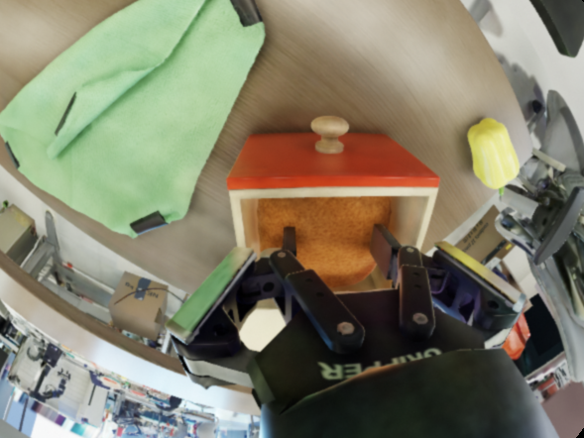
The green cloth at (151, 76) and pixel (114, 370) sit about 34.4 centimetres from each other.
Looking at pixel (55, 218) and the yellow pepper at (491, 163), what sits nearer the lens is the yellow pepper at (491, 163).
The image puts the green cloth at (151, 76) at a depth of 15.7 centimetres.
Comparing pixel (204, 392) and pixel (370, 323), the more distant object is pixel (204, 392).
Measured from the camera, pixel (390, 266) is 13.4 centimetres away.
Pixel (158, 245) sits 26.7 centimetres from the camera.
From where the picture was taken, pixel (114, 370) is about 23.4 centimetres away.
